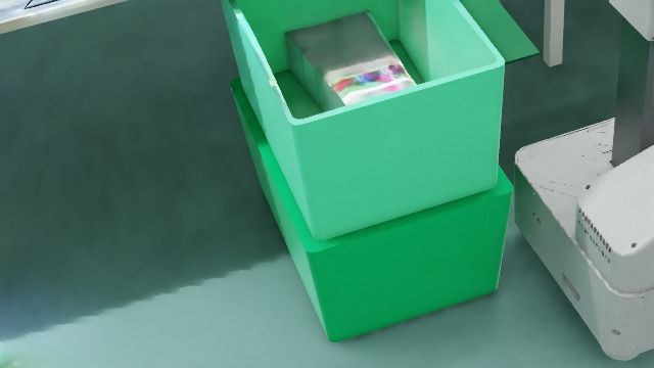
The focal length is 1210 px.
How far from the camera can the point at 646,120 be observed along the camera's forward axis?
2.455 meters

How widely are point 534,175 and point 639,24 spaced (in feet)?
1.579

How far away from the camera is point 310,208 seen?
2.415 meters

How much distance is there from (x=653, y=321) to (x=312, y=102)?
2.973ft

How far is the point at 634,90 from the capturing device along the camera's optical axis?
8.054 feet

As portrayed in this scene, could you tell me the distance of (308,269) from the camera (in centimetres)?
255.5

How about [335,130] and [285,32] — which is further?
[285,32]

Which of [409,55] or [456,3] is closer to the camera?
[456,3]

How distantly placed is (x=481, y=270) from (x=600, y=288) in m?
0.326

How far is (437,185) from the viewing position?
8.147 feet

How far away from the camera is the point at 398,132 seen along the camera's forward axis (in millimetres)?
2344

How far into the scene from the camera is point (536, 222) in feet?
8.790

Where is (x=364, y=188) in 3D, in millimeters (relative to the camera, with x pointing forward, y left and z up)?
(2418, -75, -9)

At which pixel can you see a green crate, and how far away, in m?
(423, 265), 2.608 m

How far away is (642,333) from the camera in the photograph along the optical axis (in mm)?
2468

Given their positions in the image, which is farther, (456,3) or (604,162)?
(604,162)

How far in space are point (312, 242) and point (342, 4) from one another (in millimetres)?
650

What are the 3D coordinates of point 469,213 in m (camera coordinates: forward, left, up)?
(2.535, -0.299, -0.061)
